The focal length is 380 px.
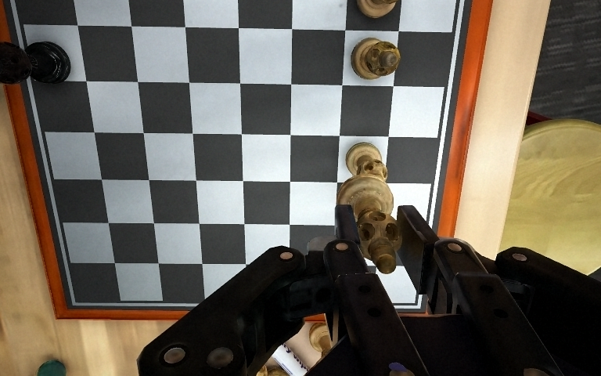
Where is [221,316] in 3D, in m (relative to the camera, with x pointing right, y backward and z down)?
(-0.019, -0.091, 0.031)

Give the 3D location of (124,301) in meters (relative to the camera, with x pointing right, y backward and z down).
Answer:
(-0.166, -0.354, 0.107)

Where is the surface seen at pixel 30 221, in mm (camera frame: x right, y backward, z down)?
(-250, -349, 31)

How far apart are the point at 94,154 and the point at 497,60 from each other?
33.8cm

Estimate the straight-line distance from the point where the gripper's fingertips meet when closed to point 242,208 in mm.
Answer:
176

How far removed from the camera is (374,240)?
0.490 feet

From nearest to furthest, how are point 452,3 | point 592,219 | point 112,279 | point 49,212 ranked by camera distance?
point 452,3, point 49,212, point 112,279, point 592,219

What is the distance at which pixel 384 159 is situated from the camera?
0.31 metres

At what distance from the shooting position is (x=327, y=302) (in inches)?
4.82

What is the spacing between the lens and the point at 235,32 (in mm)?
280

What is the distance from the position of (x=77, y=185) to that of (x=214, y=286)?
146mm

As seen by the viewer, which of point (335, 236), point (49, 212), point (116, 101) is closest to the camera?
point (335, 236)

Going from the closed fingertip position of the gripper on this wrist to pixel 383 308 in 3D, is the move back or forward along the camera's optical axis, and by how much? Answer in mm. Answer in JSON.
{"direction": "back", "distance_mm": 82}

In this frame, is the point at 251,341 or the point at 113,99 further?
the point at 113,99

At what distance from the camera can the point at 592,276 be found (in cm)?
151.8

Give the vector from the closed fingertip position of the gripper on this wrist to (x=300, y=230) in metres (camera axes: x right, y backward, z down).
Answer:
(-0.032, -0.162, 0.022)

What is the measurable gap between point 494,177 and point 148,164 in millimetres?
302

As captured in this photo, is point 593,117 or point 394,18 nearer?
point 394,18

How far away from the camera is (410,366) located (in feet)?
0.23

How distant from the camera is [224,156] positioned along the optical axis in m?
0.31

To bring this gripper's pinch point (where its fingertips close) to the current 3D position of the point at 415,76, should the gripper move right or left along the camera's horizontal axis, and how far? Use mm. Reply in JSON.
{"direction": "right", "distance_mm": 56}

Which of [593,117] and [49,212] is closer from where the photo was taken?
[49,212]

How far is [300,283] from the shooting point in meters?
0.12

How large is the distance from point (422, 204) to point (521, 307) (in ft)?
0.70

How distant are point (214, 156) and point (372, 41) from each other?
15.1cm

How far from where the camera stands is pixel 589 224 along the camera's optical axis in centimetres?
69.7

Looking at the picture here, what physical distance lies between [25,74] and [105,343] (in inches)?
11.03
